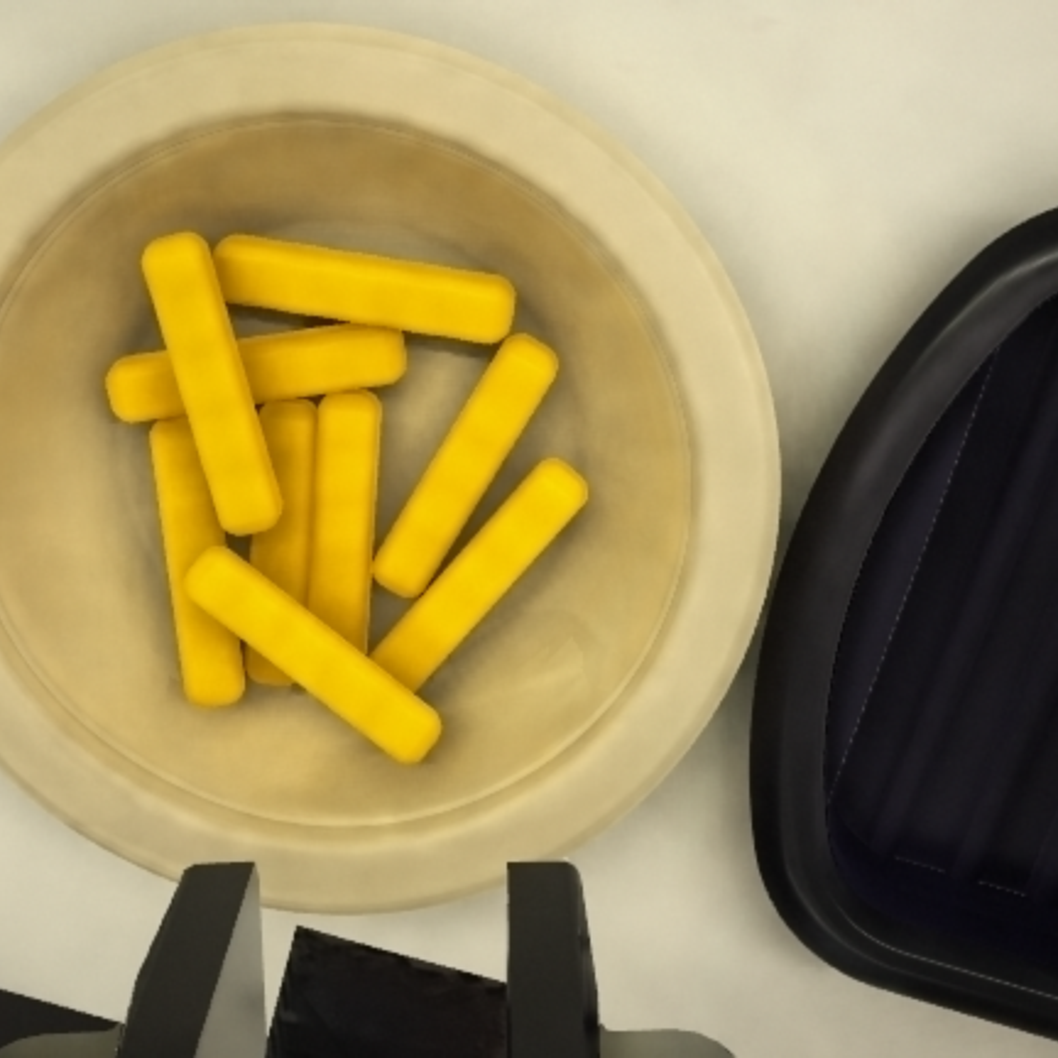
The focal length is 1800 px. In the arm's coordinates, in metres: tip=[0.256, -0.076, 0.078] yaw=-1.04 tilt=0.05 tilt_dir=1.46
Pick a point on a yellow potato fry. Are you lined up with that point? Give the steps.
Yellow potato fry: at (211, 415)
Spot straight below the gripper: (493, 525)
Gap right in the picture ≈ -0.049 m
Gap up in the picture ≈ 0.023 m
Picture right, in the arm's axes = (cos(yaw), sin(yaw)) = (cos(-1.04), sin(-1.04)) = (0.506, -0.862)
Picture up, in the arm's axes = (-sin(yaw), cos(yaw)) = (0.862, 0.506)
Move = gap right * picture right + gap up * picture up = -0.049 * (0.506, -0.862) + 0.023 * (0.862, 0.506) = (-0.005, 0.054) m
Target = tip + move = (0.256, -0.076) + (-0.005, 0.054) = (0.251, -0.022) m
Length of the move = sqrt((-0.005)^2 + 0.054^2) = 0.054 m
Lined up (within 0.02 m)? 0.054 >= 0.02, so no
